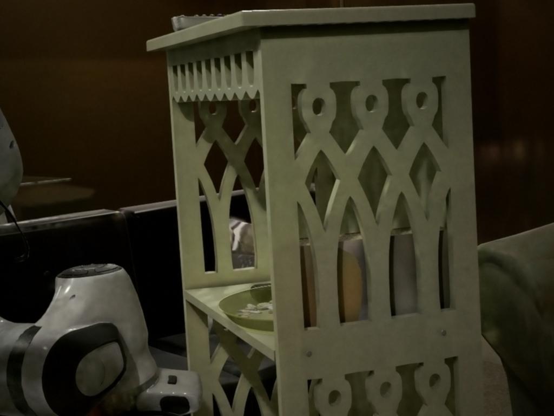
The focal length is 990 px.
- Give an estimate of the distance between the white cupboard at (404, 93) and the spot at pixel (195, 87). (in centimeters) Number only.
= 29.8
- Has the white cupboard at (404, 93) got more than 200 cm of space between it and the camera?
= no
- How much is the distance from the spot at pixel (169, 362) to the spot at pixel (419, 129)? (in centimeters) Number only.
= 156.5
- From this vantage point, how far off is the spot at pixel (60, 367)? (in centimeters) Number only.
= 95.1
- Quick sanity check: the spot at pixel (195, 87) more than 50 cm out from the camera?
= yes
- Would the spot at pixel (419, 129) be more than 55 cm from the camera in this shot?
= yes
- Check: the spot at pixel (188, 326) nearer than 110 cm to camera?
= no
- Find the distance between the spot at pixel (373, 344) and the camera. (in centimeters) Number only.
= 103.4
